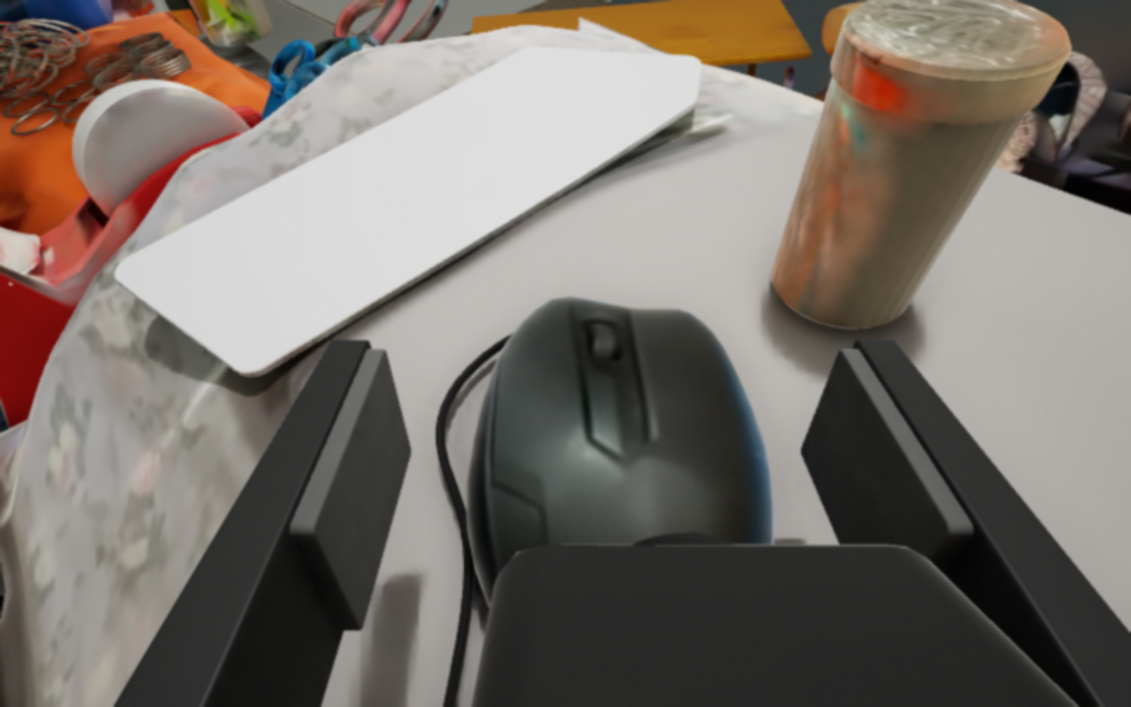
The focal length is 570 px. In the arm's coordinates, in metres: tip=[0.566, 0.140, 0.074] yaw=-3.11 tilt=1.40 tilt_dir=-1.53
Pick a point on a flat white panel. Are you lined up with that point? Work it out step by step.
Flat white panel: pixel (333, 215)
Spot straight below the gripper: (610, 430)
Error right in the image: about -0.099 m
Error up in the image: about 0.119 m
Image right, in the arm's axes = (cos(yaw), sin(yaw)) = (cos(-3.11), sin(-3.11)) = (-1.000, -0.032)
Image up, in the arm's axes = (-sin(yaw), cos(yaw)) = (0.032, -1.000)
Move = error right * image right + error up * image up = -0.099 * (-1.000, -0.032) + 0.119 * (0.032, -1.000) = (0.103, -0.116) m
Target = tip + move = (0.566, 0.140) + (0.103, -0.116) = (0.669, 0.024) m
Distance to move = sqrt(0.103^2 + (-0.116)^2) = 0.155 m
Lined up (within 0.02 m)? 0.155 >= 0.02, so no
